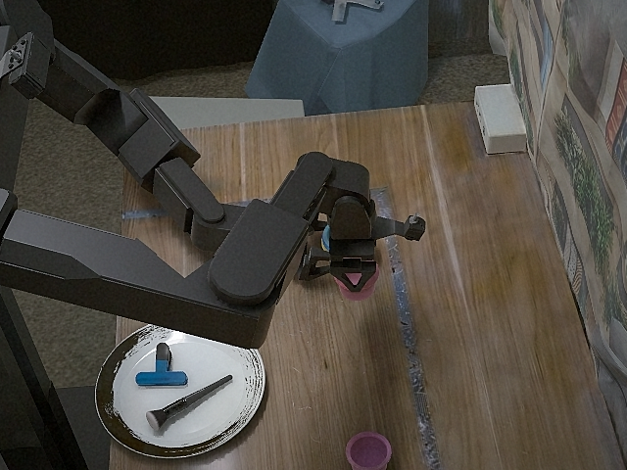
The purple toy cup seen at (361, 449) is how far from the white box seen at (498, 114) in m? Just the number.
0.72
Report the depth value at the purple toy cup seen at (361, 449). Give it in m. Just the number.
1.63
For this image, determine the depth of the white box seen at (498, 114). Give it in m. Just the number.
2.03
